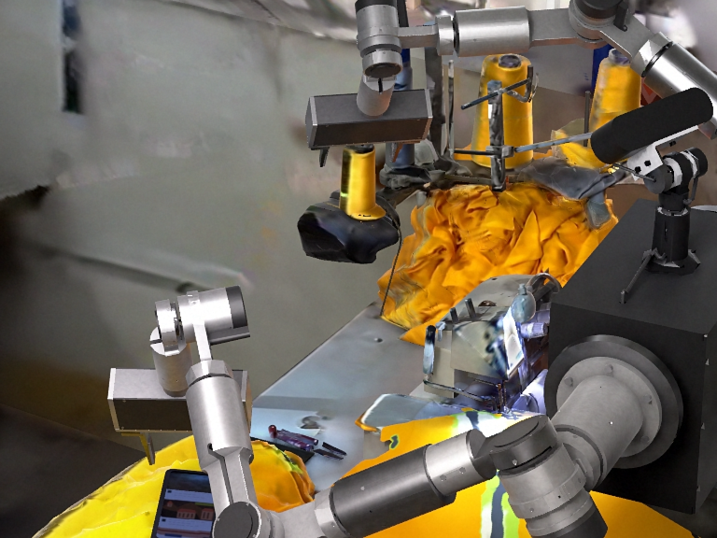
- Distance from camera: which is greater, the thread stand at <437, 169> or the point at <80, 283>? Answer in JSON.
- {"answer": "point at <80, 283>"}
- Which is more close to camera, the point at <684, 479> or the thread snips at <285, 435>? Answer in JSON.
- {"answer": "point at <684, 479>"}
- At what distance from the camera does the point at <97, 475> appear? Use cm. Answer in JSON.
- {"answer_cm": 483}
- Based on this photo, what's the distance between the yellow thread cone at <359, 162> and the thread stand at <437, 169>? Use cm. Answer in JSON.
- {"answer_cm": 23}
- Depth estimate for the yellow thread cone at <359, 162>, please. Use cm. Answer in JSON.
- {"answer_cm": 356}
